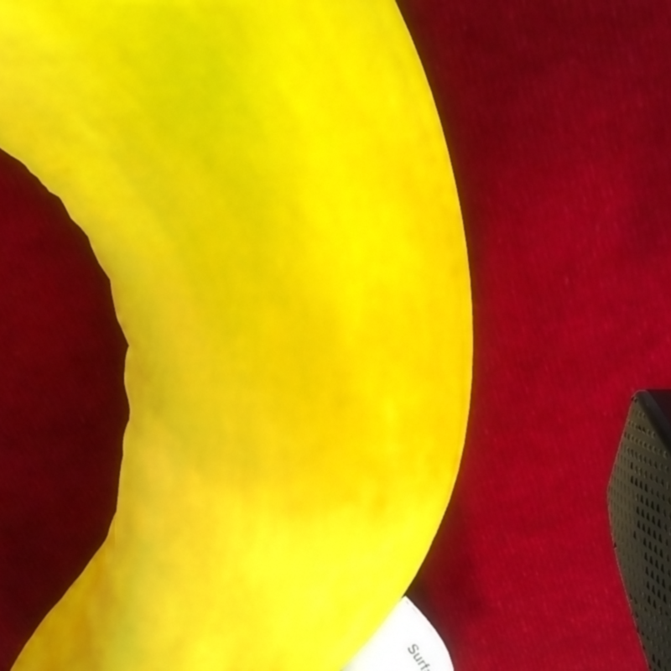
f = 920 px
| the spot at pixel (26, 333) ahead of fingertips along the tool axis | 4 centimeters |
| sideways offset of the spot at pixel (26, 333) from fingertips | 5 centimeters left |
